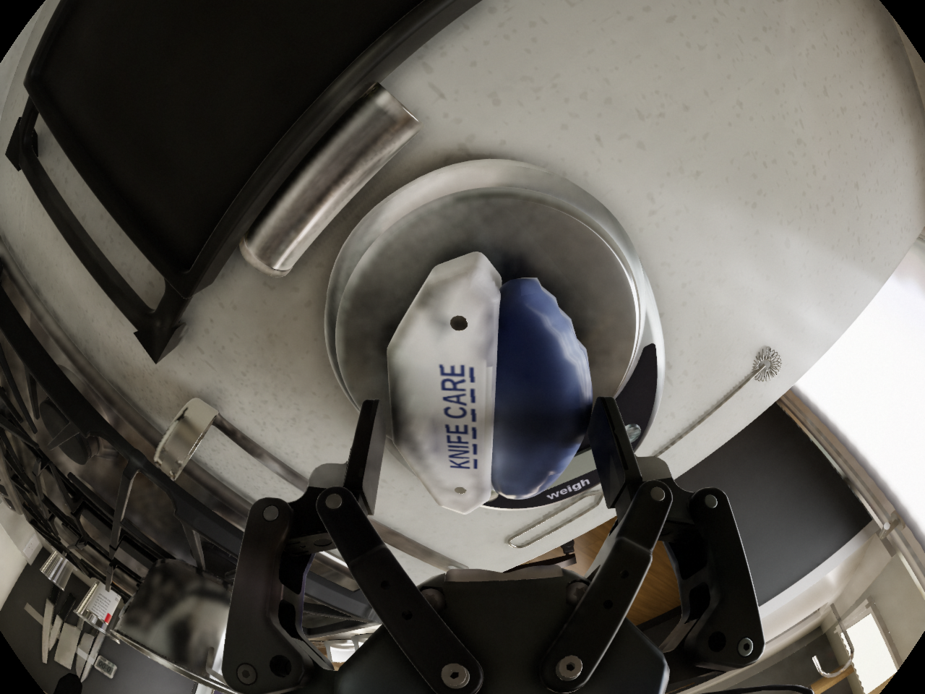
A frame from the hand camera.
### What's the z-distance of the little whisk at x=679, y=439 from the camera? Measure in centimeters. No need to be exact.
around 22 centimeters

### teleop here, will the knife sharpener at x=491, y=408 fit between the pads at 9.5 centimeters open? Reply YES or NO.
YES

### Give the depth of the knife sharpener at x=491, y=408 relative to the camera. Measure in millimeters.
around 129 millimeters

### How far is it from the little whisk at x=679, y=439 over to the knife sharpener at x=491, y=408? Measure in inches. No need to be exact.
around 7 inches

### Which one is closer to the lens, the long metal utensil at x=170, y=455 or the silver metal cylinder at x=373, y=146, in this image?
the silver metal cylinder

